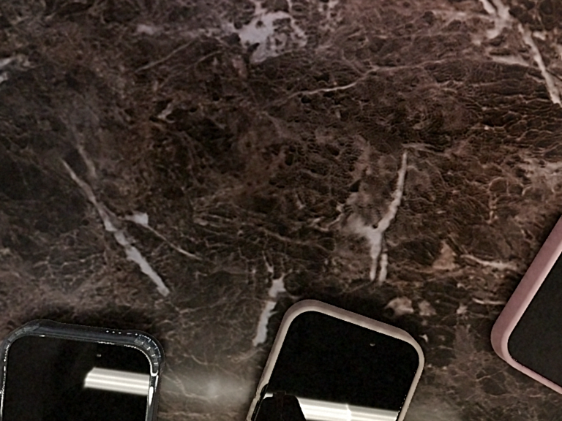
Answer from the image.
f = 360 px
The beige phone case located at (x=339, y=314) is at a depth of 178 millimeters.
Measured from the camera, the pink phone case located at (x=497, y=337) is 189 millimeters away.
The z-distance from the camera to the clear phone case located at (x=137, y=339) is 174 millimeters.
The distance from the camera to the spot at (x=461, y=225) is 191 millimeters.
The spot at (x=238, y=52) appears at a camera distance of 177 millimeters.
